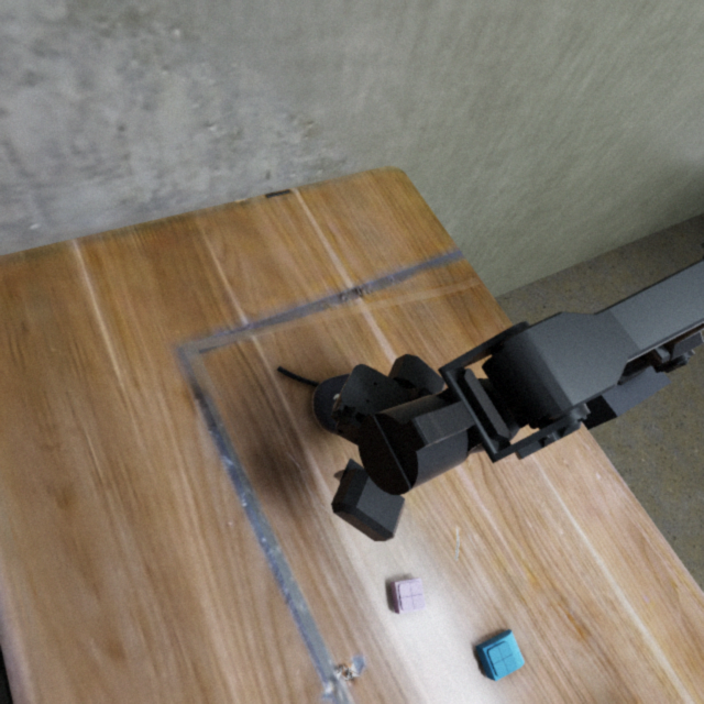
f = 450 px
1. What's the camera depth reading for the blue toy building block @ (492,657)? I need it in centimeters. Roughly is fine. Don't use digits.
forty-nine centimetres
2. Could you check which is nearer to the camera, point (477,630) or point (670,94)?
point (477,630)
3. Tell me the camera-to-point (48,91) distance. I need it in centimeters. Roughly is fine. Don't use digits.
forty-seven centimetres
